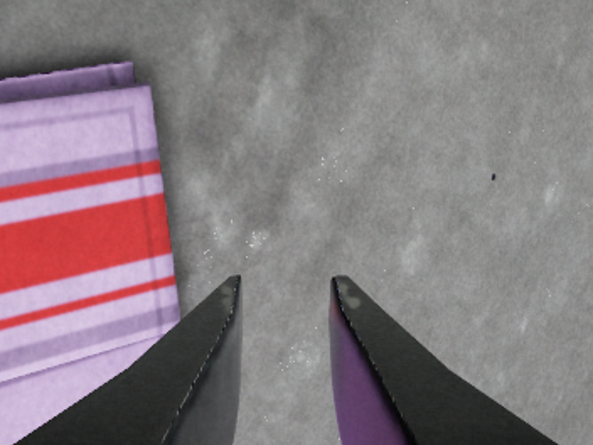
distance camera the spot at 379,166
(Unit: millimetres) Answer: Maybe 305 mm.
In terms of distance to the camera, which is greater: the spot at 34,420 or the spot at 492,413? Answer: the spot at 34,420
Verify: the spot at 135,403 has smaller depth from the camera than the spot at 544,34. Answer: Yes.
